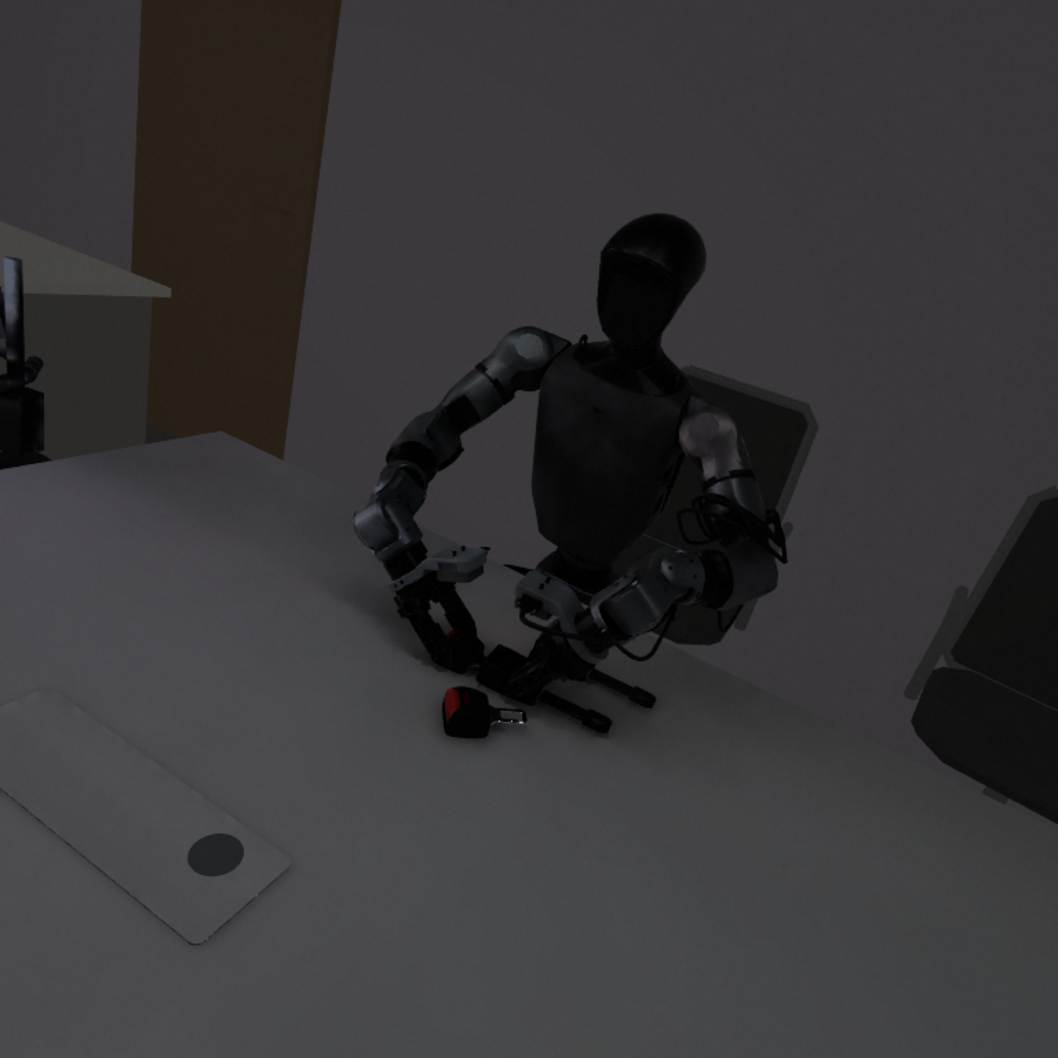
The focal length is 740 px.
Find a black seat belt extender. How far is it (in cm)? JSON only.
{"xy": [466, 656], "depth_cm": 83.9}
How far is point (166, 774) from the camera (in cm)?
61.3
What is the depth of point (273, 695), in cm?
73.8
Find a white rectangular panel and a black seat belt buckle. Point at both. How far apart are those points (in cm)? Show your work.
White rectangular panel: at (170, 858), depth ~ 54.5 cm
Black seat belt buckle: at (506, 664), depth ~ 83.0 cm
Gap in the image plane ~ 25.6 cm
Depth gap = 83.0 - 54.5 = 28.5 cm
Straight-line distance = sqrt(gap in the image plane**2 + depth gap**2) = sqrt(25.6**2 + 28.5**2) = 38.3 cm
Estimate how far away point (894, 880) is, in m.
0.718
